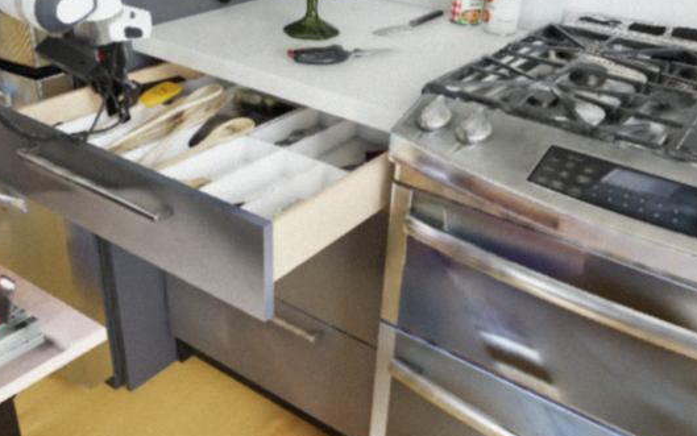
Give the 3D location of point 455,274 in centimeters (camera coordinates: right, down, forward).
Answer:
(17.4, 9.2, 119.8)

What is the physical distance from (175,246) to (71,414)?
37.29 inches

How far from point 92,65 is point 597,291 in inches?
34.29

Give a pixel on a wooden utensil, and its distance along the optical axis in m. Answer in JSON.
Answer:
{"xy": [215, 104], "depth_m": 1.433}

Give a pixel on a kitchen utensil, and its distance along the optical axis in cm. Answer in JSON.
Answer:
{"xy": [164, 92], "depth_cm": 148.6}

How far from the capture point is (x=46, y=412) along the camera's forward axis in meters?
1.81

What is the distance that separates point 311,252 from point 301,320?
1.617ft

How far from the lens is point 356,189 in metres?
1.17

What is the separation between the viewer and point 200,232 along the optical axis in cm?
103.6

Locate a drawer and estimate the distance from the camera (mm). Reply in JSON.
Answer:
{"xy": [92, 195], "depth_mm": 1169}

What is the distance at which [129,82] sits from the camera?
132.8 centimetres

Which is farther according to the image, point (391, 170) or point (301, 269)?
point (301, 269)

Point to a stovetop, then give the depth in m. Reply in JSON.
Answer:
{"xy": [544, 32], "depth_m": 1.527}

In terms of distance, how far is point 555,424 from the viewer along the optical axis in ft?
3.92

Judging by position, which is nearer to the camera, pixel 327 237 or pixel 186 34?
pixel 327 237

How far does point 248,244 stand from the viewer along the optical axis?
0.98 metres

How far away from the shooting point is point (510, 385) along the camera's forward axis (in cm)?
121.7

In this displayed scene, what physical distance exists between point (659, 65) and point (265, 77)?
72.2 cm

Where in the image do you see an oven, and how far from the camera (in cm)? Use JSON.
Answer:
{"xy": [639, 369], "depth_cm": 106.4}

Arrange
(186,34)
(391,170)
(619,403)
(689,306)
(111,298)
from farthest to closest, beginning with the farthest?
(111,298), (186,34), (391,170), (619,403), (689,306)

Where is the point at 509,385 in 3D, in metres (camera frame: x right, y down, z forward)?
(0.267, 0.278, 1.219)

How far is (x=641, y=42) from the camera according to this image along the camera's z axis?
1.46 metres
